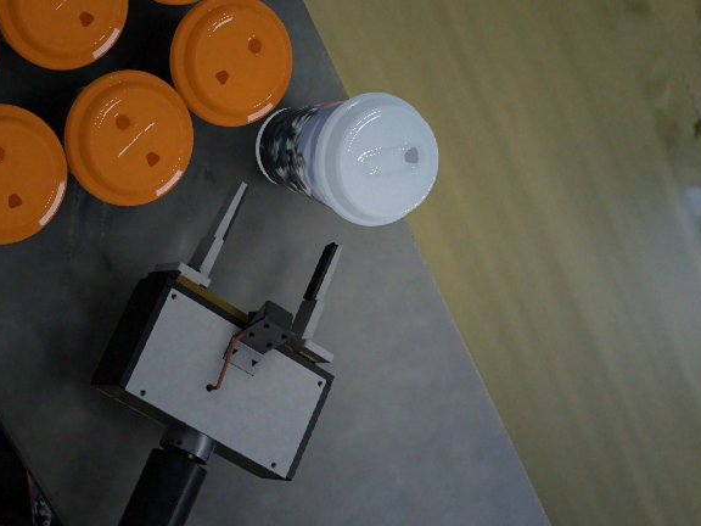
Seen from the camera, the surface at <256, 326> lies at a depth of 118.9 cm.
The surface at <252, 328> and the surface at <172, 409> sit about 7.8 cm from each other.
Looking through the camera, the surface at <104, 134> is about 113.3 cm away.
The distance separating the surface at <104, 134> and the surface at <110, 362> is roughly 15.8 cm.
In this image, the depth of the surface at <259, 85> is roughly 118.2 cm.
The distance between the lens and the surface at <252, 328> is 119.0 cm.
